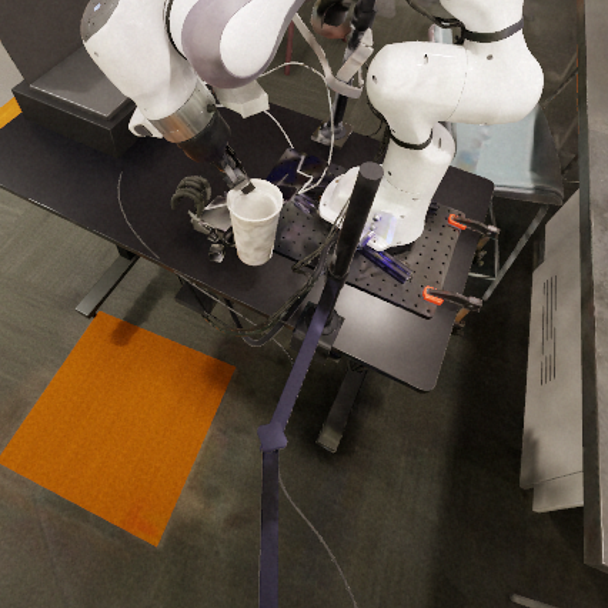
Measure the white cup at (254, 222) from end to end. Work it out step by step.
Real span ≈ 15.8 cm
Edges: (254, 178), (254, 265)
Apparent span = 265 - 178 = 87 px
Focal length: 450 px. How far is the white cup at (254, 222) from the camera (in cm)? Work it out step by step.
Depth = focal length * real span / apparent span = 450 * 15.8 / 87 = 81.7 cm
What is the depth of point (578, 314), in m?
1.508
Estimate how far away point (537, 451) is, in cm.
146.3
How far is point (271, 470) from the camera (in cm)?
53.2
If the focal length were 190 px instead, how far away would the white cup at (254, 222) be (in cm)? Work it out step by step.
Depth = focal length * real span / apparent span = 190 * 15.8 / 87 = 34.5 cm
